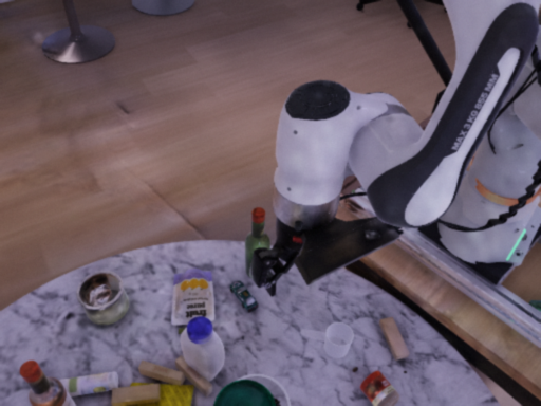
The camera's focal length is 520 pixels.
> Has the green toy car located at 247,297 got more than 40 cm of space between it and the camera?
Yes
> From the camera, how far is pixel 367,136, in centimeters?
59.4 cm
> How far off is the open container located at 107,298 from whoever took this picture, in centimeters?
91.7 cm
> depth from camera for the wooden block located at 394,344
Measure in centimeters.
91.7 cm
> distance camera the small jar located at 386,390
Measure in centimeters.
82.9 cm
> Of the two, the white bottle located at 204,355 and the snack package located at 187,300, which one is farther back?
The snack package
